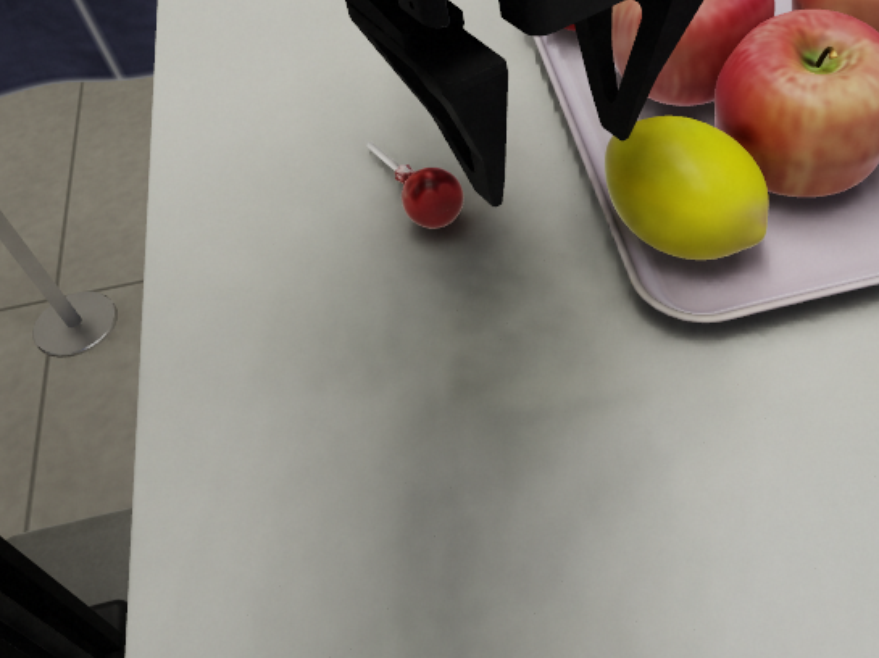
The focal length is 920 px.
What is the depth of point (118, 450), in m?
1.226
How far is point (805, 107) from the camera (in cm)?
37.0
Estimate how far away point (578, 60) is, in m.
0.490
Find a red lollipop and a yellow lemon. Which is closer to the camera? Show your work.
Red lollipop: pixel (433, 207), depth ≈ 40.3 cm
Yellow lemon: pixel (713, 205), depth ≈ 36.1 cm
Comparison: 36.1 < 40.3
Closer to the camera: yellow lemon
